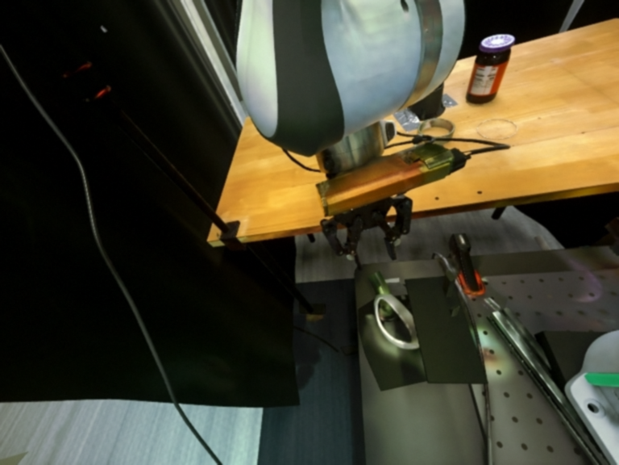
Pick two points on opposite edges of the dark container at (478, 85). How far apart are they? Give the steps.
True span ≈ 7.4 cm
Opposite edges: (472, 69), (502, 79)
Span in the image = √((502 − 472)² + (79 − 69)²) = 32 px
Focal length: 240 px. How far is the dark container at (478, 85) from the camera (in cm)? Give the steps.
Distance from the camera = focal length × true span / span in the image = 240 × 7.4 / 32 = 55.5 cm
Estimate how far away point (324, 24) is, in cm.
11.8
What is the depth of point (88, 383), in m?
0.32
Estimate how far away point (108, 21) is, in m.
0.47
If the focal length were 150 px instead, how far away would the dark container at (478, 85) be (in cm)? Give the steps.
Distance from the camera = focal length × true span / span in the image = 150 × 7.4 / 32 = 34.7 cm
